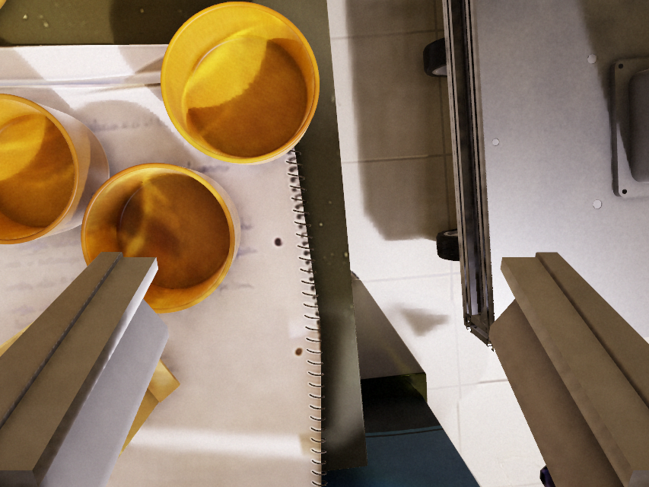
In three-dimensional space, how far apart are the spot at (63, 297) and the spot at (197, 217), in cm? Tell me briefly.
Best guess: 25 cm.
Is the gap between the camera and the spot at (197, 217) smaller than 20 cm? Answer yes or no.
no
The spot at (63, 297) — depth, in cm? Answer in a sentence.
The depth is 10 cm.
I want the one farther from the camera, the spot at (94, 240) or the spot at (502, 32). Tell me briefly.
The spot at (502, 32), by depth.
Is it the spot at (500, 300) or the spot at (252, 367) that's farther from the camera? Answer in a sentence.
I'd go with the spot at (500, 300).
What is the depth value of the spot at (222, 326), in cm? Tell me briefly.
37 cm.
